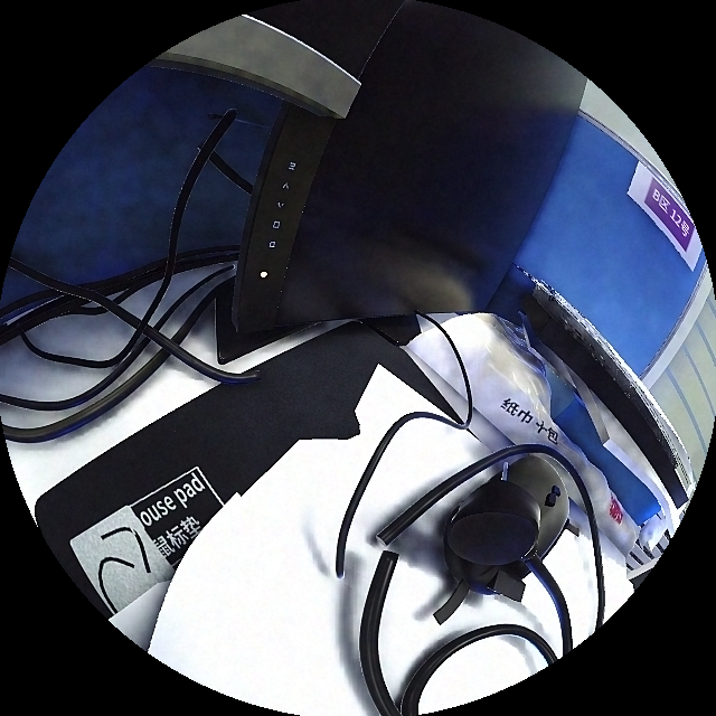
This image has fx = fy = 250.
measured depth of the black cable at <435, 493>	3.9 in
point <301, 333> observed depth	7.2 in
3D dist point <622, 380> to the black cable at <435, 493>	8.0 in
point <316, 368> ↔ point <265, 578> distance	4.8 in
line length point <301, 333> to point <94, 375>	5.8 in
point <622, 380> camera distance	5.1 in
